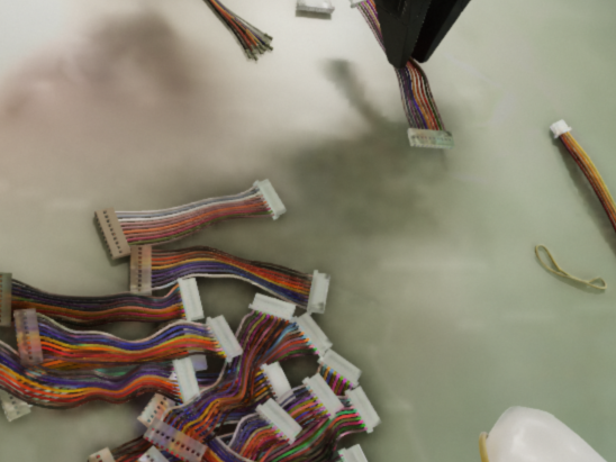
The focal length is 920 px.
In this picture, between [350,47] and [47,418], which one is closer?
[47,418]

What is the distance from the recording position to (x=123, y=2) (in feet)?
1.68

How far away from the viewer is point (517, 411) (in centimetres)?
33.4

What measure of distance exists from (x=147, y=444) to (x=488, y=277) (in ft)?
0.73

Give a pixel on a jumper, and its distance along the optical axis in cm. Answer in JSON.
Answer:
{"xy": [318, 293], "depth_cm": 47.3}

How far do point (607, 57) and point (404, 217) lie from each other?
0.22 metres

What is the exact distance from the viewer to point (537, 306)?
0.54 m

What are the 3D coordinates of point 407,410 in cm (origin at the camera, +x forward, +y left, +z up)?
(47.2, -5.0, -9.2)

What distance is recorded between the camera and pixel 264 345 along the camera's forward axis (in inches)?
17.58

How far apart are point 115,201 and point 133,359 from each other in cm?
8.7

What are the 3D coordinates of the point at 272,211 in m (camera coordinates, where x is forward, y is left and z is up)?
(0.488, 0.019, 0.010)

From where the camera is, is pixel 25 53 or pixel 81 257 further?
pixel 25 53

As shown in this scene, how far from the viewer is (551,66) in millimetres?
628

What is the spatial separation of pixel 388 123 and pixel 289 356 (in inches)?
6.66

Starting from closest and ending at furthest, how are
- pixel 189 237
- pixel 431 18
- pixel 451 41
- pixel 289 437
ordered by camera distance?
pixel 289 437, pixel 189 237, pixel 431 18, pixel 451 41

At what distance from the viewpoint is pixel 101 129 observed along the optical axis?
472mm

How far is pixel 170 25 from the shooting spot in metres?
0.52

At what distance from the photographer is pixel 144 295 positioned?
0.44m
